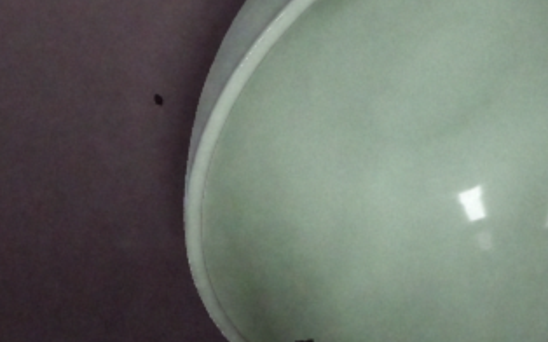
How far away does the green bowl located at column 538, row 168 sit from the point where this was shot? -> 23.0 cm or so.
Is pixel column 241, row 58 farther from the camera than pixel column 138, row 241, or is it the other way around? -> Pixel column 138, row 241, I'd say.
Can you measure the green bowl located at column 538, row 168 to pixel column 241, row 58? -> Best guess: 12.0 cm.
From the camera, how far is pixel column 84, row 149? -> 21.1 cm, roughly.
Is pixel column 533, row 142 set back farther from the camera than pixel column 68, row 9? (Y/N) -> Y
Give me the depth of pixel column 199, row 21. -> Estimated at 19.6 cm.
Report the depth value at pixel column 255, row 119. -> Its depth is about 20.0 cm.
